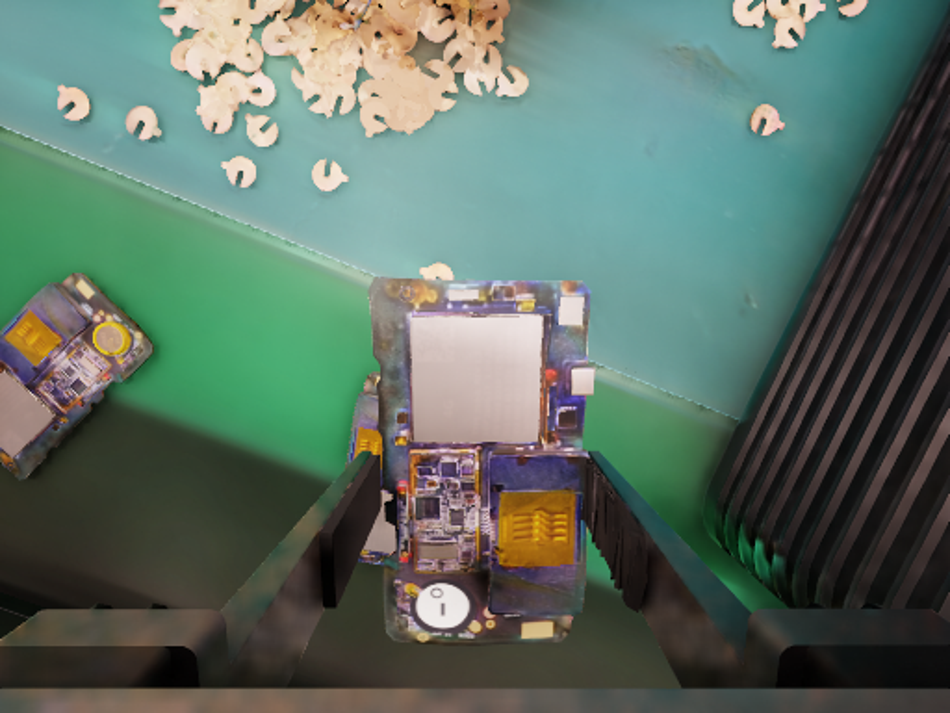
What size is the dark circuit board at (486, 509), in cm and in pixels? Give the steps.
Actual size ≈ 12.7 cm
Opposite edges: (479, 280), (491, 643)
Apparent size = √((491 - 479)² + (643 - 280)²) = 363 px
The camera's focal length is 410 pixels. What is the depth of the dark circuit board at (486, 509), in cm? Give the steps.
Distance = focal length · actual size / apparent size = 410 · 12.7 / 363 = 14.3 cm
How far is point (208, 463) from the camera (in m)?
0.272
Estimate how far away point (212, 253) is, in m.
0.258
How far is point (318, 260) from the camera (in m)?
0.259
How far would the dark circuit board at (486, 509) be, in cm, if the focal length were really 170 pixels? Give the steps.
Distance = focal length · actual size / apparent size = 170 · 12.7 / 363 = 5.9 cm
